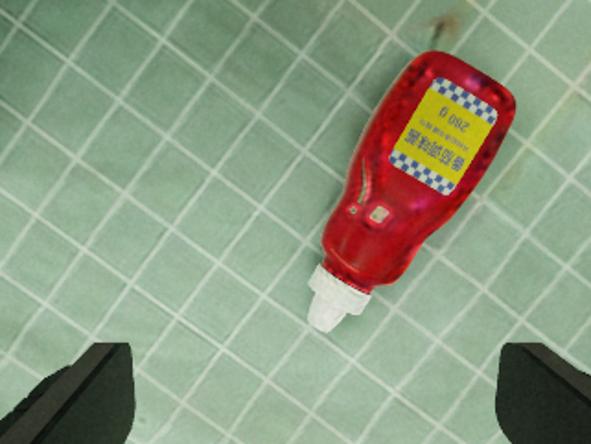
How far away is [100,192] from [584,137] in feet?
1.091

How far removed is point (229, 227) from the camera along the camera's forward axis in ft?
0.896

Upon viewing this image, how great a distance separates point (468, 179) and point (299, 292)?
5.15 inches

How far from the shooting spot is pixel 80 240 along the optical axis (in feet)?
0.880

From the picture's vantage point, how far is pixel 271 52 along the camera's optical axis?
263 millimetres

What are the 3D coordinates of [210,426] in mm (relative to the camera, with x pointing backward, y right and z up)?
(-282, -61, -147)

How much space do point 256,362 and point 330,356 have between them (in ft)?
0.174

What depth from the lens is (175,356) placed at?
0.280m

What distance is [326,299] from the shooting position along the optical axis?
0.240 meters

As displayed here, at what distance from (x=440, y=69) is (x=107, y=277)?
24.9 cm

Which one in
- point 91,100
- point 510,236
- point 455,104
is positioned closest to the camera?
point 455,104

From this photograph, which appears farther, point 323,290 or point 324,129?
point 324,129

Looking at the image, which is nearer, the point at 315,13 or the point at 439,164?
the point at 439,164

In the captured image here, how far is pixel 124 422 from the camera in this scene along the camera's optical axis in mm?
86

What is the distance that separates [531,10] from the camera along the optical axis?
27.0cm

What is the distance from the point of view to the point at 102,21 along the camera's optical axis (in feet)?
0.839

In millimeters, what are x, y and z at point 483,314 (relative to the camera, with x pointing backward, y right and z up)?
(-287, 133, -65)
